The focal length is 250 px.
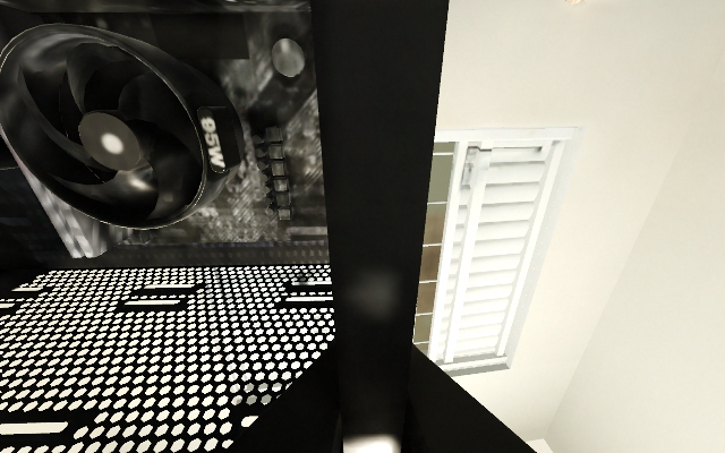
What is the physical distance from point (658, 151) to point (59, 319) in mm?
1324

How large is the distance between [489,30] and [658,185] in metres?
0.792

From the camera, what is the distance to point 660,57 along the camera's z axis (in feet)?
2.227

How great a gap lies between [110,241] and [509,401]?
1.598 metres

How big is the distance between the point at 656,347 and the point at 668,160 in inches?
25.04

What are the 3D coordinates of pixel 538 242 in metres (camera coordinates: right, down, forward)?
(0.640, 0.060, 0.924)

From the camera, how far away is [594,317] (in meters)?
1.063

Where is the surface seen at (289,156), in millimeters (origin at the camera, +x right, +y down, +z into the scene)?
(-54, -52, 190)

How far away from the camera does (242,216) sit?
20.9cm

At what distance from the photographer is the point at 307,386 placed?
0.188 feet

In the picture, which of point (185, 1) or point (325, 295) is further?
point (325, 295)

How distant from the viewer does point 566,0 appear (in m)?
0.597

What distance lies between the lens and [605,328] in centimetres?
104.9

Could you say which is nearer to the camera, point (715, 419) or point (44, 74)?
point (44, 74)

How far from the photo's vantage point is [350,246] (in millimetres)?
34

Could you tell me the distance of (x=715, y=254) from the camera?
734 millimetres

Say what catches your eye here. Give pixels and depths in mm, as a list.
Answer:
- black pc case (134, 162): 134 mm

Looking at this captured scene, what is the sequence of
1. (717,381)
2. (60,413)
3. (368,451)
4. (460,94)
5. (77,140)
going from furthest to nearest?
(717,381) > (460,94) > (77,140) > (60,413) > (368,451)
